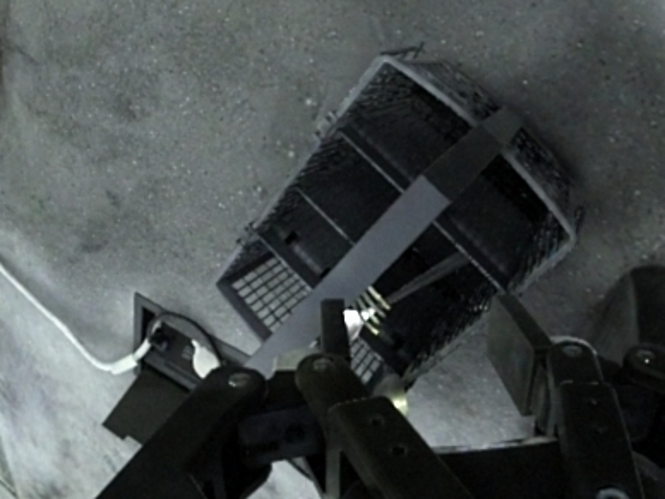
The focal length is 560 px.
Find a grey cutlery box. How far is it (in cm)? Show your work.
Pixel: (398, 162)
Edge pixels: (294, 165), (480, 327)
Size in pixels = sqrt((480 - 294)^2 + (327 - 165)^2) = 247 px
Actual size ≈ 15.2 cm
Distance from the camera = focal length * actual size / size in pixels = 560 * 15.2 / 247 = 34.5 cm
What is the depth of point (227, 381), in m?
0.12
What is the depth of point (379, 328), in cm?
38.5
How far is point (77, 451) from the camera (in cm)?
86.9
